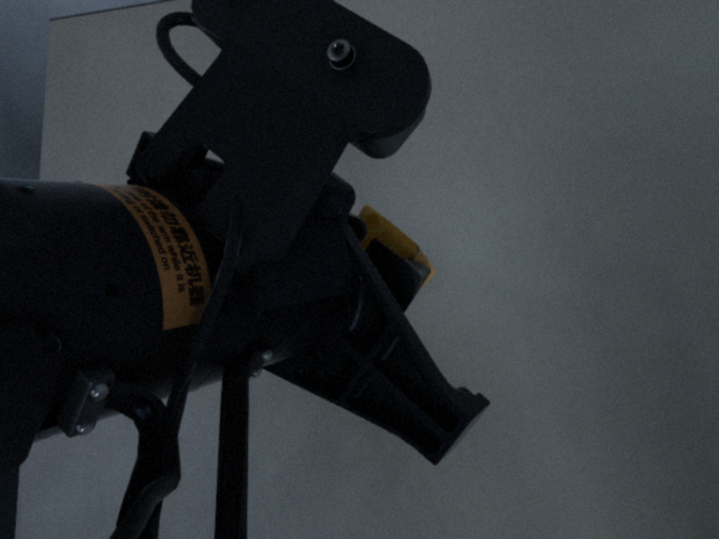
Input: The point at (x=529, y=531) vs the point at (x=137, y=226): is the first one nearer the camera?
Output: no
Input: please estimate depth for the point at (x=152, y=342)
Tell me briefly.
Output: Along the camera's viewing axis, the point at (x=152, y=342) is 12.6 centimetres out.
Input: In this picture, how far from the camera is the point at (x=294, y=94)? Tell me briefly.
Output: The point at (x=294, y=94) appears at a camera distance of 14.7 centimetres.
